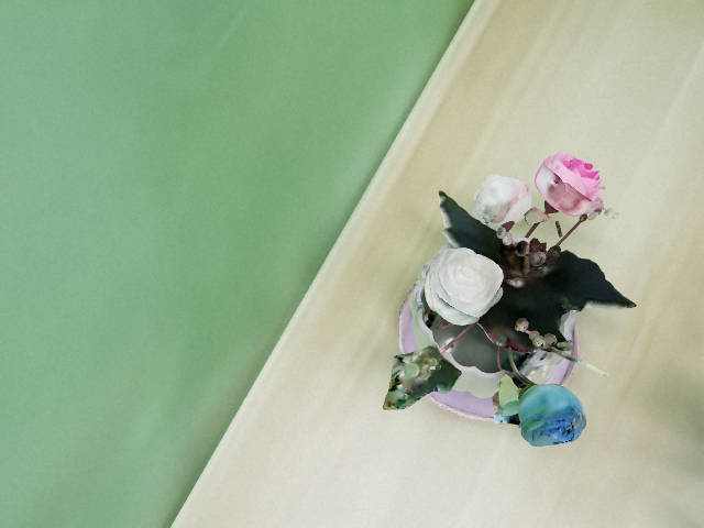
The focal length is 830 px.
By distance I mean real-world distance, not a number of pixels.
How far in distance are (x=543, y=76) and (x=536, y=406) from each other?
30.1 centimetres

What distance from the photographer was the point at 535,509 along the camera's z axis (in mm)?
509

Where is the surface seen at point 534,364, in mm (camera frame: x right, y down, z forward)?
(98, 54, 446)

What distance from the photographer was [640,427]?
517 mm

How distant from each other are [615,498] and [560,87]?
0.283m

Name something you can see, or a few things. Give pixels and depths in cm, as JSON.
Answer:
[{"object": "blue rosebud", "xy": [546, 422], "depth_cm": 37.2}, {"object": "white pot", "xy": [483, 319], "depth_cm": 41.9}]

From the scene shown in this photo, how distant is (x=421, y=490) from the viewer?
1.703 feet

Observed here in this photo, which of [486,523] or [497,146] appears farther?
[497,146]

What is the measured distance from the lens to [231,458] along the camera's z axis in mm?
537

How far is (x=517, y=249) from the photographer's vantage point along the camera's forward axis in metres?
0.420

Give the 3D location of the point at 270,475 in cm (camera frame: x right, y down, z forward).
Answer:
(-5.3, 13.6, 53.1)

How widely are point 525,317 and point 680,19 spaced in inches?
12.09

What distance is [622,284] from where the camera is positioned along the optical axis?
544 millimetres

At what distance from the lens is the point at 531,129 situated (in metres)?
0.583

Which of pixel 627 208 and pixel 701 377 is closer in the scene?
pixel 701 377

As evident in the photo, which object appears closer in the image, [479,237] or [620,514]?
[479,237]

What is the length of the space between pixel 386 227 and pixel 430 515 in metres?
0.193

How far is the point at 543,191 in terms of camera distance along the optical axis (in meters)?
0.442
